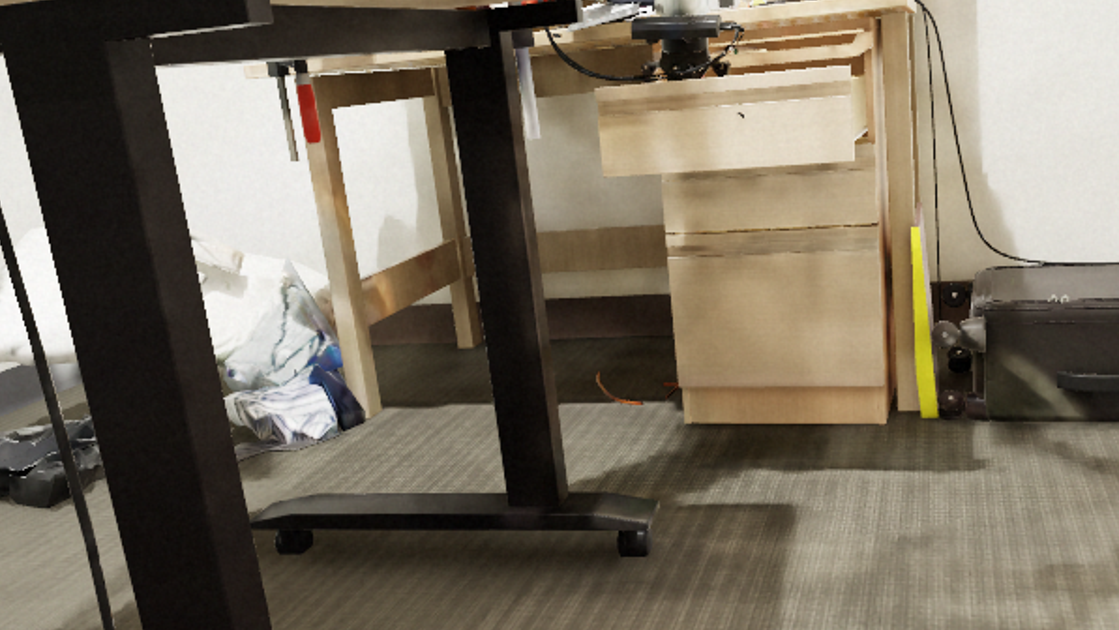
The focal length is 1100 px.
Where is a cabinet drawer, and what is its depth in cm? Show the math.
Pixel: (814, 124)
Opposite edges: (729, 77), (737, 168)
Apparent size = sqrt((737 - 729)^2 + (168 - 77)^2) = 91 px
Actual size: about 13.5 cm
Depth = focal length * actual size / apparent size = 1100 * 13.5 / 91 = 163.2 cm
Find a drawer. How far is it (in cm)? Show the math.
Pixel: (827, 334)
Opposite edges: (673, 312), (880, 304)
Apparent size = sqrt((880 - 673)^2 + (312 - 304)^2) = 207 px
Actual size: about 38.5 cm
Depth = focal length * actual size / apparent size = 1100 * 38.5 / 207 = 204.6 cm
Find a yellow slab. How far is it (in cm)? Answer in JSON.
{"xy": [925, 334], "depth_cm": 202.1}
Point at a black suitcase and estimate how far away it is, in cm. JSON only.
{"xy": [1099, 347], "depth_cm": 189.6}
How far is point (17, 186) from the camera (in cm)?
284.3
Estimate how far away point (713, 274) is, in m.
2.05
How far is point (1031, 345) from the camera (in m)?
1.93
